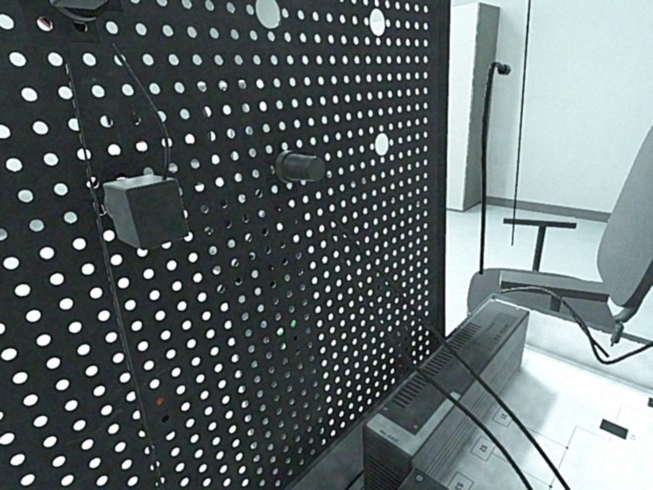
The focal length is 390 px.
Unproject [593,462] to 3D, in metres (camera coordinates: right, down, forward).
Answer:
(0.286, 0.233, 0.414)

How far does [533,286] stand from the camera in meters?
1.076

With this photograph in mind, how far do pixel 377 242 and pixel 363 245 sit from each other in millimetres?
25

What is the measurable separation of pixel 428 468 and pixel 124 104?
0.389 m

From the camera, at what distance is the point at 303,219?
1.134 ft

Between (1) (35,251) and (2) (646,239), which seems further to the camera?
(2) (646,239)

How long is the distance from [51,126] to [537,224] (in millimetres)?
1675

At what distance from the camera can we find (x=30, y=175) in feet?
0.655

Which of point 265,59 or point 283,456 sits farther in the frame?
point 283,456

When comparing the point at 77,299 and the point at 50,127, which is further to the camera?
the point at 77,299

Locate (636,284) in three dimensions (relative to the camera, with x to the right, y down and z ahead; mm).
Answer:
(861, 110, 1073)

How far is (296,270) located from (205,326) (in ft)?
0.311

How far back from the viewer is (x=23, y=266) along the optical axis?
20.5 cm

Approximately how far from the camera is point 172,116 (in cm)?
24.6

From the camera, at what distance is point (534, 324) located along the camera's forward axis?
584 mm

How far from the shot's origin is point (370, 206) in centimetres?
40.9

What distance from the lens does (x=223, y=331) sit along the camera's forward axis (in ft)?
1.004
